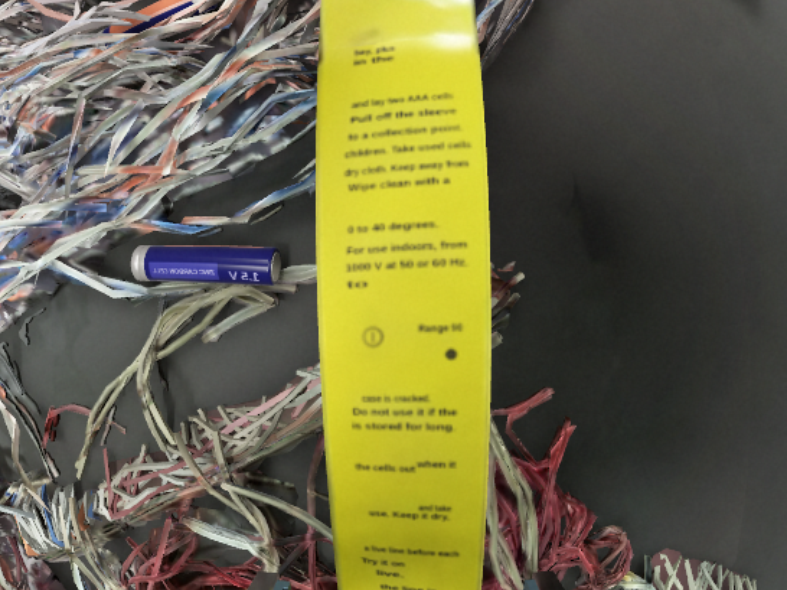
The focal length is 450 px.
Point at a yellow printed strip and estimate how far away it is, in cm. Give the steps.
Location: (423, 221)
Endpoints: (318, 340), (491, 336)
Apparent size = √((491 - 318)² + (340 - 336)²) = 173 px
Physical size ≈ 3.1 cm
Depth = focal length · physical size / apparent size = 450 · 3.1 / 173 = 8.1 cm
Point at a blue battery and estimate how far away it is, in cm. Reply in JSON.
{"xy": [188, 263], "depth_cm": 11.0}
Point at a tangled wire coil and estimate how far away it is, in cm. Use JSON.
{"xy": [206, 106], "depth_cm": 8.1}
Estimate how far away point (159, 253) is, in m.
0.110
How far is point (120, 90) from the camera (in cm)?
7.5
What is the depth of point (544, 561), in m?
0.127
